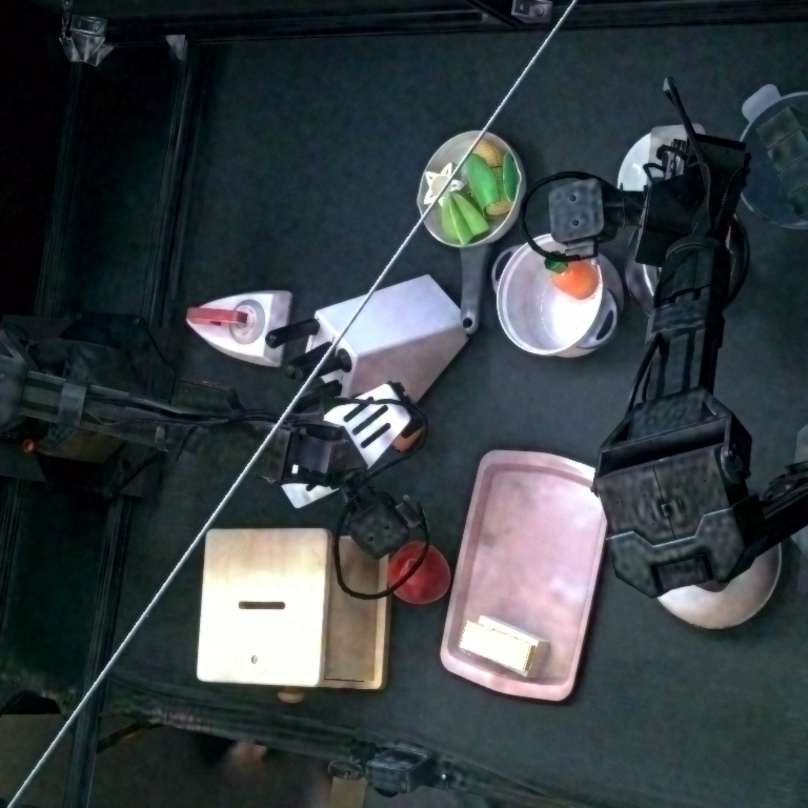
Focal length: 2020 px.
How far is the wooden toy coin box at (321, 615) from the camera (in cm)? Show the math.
Real size ~ 18.6 cm
Endpoints: (201, 609), (390, 620)
Size in the image = sqrt((390 - 201)**2 + (620 - 609)**2) = 189 px
Distance from the camera = focal length * real size / size in the image = 2020 * 18.6 / 189 = 198.8 cm
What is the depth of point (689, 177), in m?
1.460
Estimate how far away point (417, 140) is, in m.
2.059
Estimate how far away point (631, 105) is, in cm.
191.8
